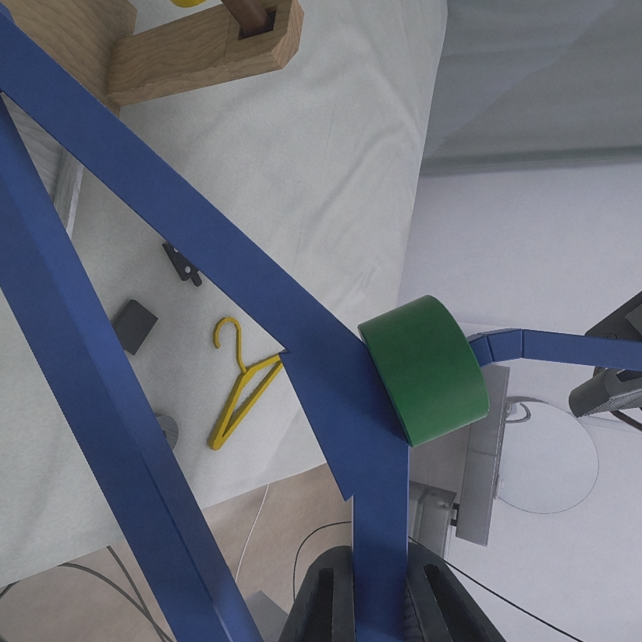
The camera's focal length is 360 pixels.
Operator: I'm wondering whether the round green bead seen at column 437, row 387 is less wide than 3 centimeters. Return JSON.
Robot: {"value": true}
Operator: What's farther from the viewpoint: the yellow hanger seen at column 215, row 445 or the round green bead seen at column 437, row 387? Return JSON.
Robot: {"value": "yellow hanger"}
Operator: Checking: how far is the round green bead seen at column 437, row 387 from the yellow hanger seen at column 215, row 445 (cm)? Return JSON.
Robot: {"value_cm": 44.1}
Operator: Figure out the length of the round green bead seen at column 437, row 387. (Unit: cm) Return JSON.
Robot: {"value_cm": 2.2}
